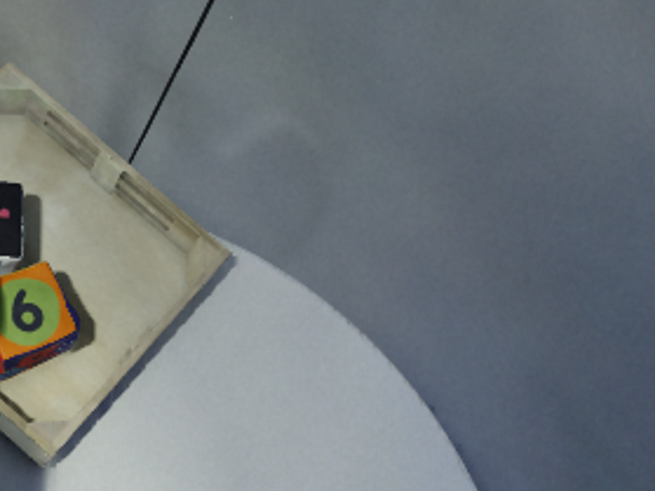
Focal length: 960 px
- So how far away from us is the multicoloured cube at (38, 311) in this picture in cm?
- roughly 82.0 cm
- How much further away from here is the point at (125, 146) than the point at (228, 478) in cm?
- roughly 62.0 cm
- Who is nearer to the camera, the point at (278, 111) or the point at (158, 351)?
- the point at (158, 351)
- Tell me the distance from the viewpoint to the point at (388, 398). Give it in cm.
- roughly 103.3 cm
- Is the point at (250, 271) at less than 250 cm from the camera? True or false?
- true
- At what distance from the camera does the point at (214, 447) appear in cm?
- roughly 92.7 cm
